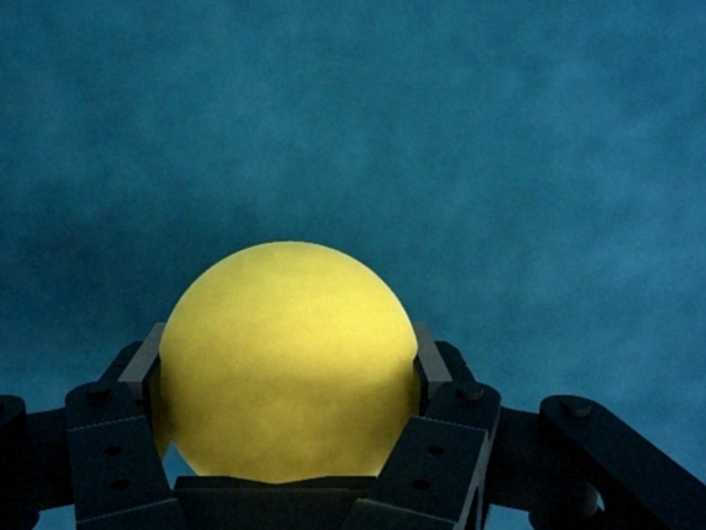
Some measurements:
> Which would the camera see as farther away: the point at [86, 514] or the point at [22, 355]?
point at [22, 355]
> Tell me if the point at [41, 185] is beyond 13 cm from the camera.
yes
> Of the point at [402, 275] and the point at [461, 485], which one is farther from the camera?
point at [402, 275]
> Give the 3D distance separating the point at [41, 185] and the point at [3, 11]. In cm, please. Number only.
5.7
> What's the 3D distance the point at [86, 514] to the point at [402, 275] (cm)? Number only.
16.2
